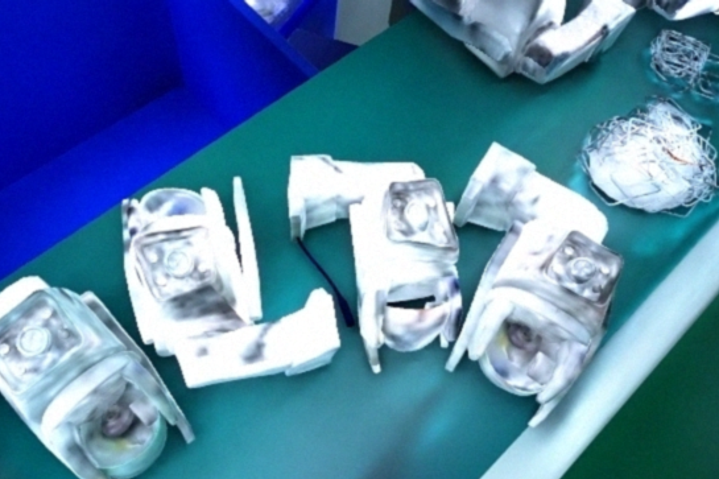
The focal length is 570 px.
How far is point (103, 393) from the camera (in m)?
0.45
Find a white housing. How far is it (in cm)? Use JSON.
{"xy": [182, 292], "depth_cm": 42.9}
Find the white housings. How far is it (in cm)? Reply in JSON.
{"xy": [544, 319], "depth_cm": 47.3}
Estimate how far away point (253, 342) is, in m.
0.47
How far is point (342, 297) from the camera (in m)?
0.54
